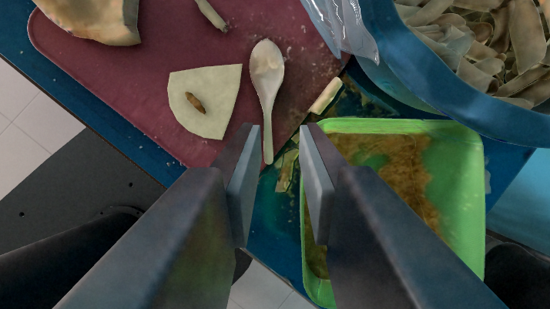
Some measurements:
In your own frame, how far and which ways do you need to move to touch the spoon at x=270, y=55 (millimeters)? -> 8 mm left, 39 mm up, 116 mm forward.
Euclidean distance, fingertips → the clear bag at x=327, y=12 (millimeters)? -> 66 mm.
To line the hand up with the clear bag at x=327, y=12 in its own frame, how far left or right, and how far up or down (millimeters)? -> 24 mm right, 55 mm up.
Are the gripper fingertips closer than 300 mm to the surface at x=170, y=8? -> Yes.
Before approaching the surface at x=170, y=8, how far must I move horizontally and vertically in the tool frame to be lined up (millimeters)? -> 98 mm left, 77 mm up.
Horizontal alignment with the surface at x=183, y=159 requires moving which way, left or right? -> Left.
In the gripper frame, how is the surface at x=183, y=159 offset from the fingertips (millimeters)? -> 88 mm left, 47 mm down, 76 mm forward.
